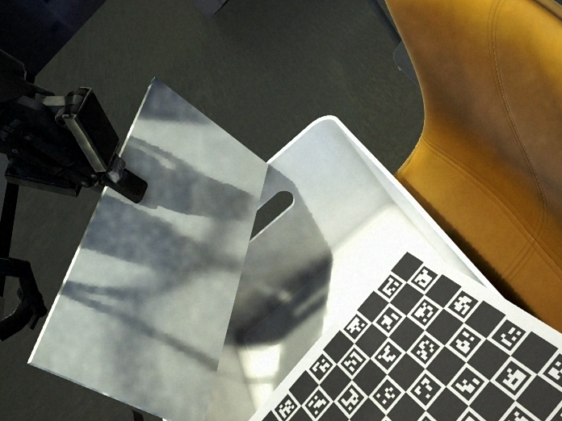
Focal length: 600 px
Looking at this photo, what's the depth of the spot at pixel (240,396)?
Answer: around 0.662 m
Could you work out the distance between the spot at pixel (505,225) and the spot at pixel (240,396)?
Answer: around 0.340 m
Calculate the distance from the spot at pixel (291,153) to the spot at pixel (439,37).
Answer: around 0.216 m
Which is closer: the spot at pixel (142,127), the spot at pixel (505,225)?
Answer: the spot at pixel (142,127)
